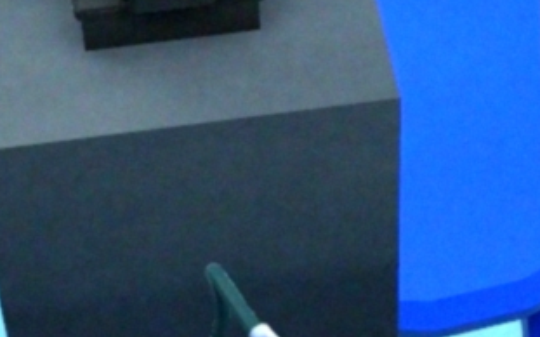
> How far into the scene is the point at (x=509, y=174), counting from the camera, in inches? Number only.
41.6
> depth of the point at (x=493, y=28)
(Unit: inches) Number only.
44.2
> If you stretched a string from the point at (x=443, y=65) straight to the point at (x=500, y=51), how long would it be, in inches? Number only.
1.2
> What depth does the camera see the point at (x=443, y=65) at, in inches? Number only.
43.6
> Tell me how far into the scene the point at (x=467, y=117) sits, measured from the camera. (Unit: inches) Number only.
42.6
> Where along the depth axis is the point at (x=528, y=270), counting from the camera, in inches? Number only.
40.1
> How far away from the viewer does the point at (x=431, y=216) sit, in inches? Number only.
41.0
